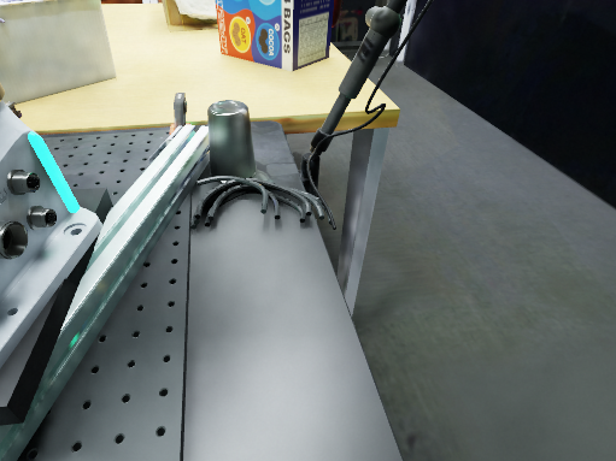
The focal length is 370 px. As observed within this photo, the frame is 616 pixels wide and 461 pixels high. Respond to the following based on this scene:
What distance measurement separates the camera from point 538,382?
109.8 cm

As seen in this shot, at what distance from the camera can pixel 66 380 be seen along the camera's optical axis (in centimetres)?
25.2

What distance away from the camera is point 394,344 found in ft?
3.795

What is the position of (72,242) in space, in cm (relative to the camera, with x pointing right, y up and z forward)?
(-17.7, -0.9, 26.5)

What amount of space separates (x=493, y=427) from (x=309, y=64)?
1025 millimetres

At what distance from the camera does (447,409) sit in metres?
1.021

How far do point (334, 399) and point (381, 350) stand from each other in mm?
919

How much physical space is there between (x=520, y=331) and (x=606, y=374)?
0.226 meters

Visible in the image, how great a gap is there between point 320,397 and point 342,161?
178.4 cm

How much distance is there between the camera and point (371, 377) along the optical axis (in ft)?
0.942

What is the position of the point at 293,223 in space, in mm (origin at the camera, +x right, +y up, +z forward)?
(-17, 9, 418)

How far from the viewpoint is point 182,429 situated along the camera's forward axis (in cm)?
24.3

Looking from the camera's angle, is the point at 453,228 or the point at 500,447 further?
the point at 453,228

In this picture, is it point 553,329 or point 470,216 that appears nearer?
point 553,329

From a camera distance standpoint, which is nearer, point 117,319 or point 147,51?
point 117,319

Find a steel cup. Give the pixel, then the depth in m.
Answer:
(232, 147), 0.439 m

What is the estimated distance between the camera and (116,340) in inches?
11.07

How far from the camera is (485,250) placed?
1.499 meters
